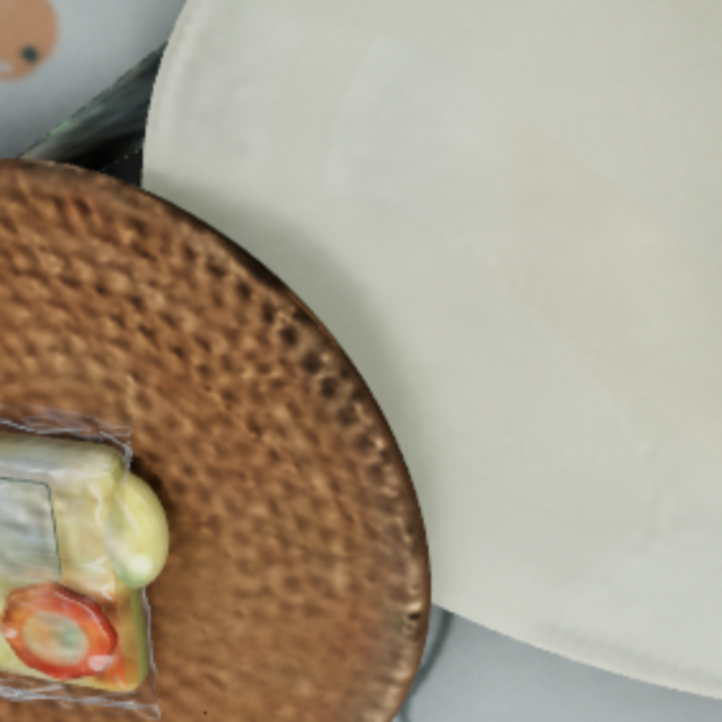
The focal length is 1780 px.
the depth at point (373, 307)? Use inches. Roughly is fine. About 13 in from the camera.
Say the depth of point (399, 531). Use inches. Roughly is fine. That's 13 in.
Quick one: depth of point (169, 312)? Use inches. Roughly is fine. Depth: 12 in.
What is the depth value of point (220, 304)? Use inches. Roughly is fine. It's 12 in away.
